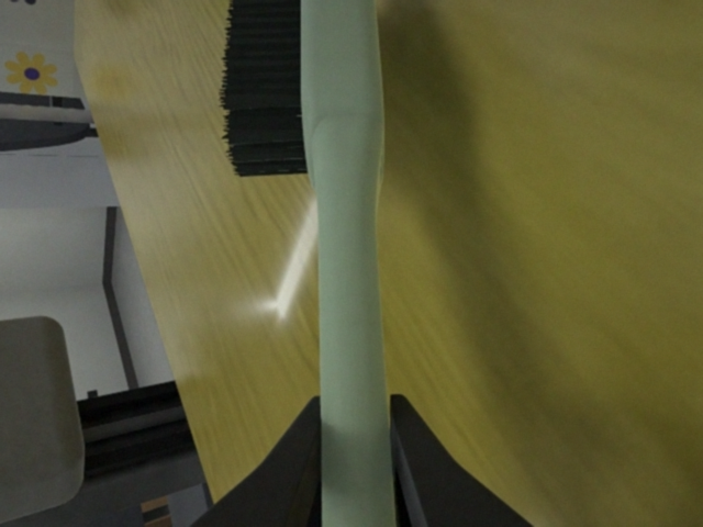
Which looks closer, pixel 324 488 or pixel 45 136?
pixel 324 488

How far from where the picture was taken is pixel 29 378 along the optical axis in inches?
17.74

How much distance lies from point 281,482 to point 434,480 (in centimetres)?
2.2

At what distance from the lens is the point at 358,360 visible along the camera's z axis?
3.86 inches

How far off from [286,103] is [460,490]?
9.5cm

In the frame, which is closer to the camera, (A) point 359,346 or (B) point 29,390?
(A) point 359,346

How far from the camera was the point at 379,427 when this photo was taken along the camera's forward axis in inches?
3.72

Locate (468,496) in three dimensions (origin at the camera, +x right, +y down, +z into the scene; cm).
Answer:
(1.6, 3.1, 6.8)

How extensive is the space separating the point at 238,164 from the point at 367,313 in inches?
2.30

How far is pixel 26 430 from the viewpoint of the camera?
419 millimetres

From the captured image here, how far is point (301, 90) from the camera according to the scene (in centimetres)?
12.2

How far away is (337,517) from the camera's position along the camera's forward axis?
0.288 ft

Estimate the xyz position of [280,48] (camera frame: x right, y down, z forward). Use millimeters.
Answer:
(-18, -56, 133)

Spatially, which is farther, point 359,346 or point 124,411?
point 124,411

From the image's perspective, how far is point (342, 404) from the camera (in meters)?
0.095

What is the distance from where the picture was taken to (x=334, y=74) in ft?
0.393
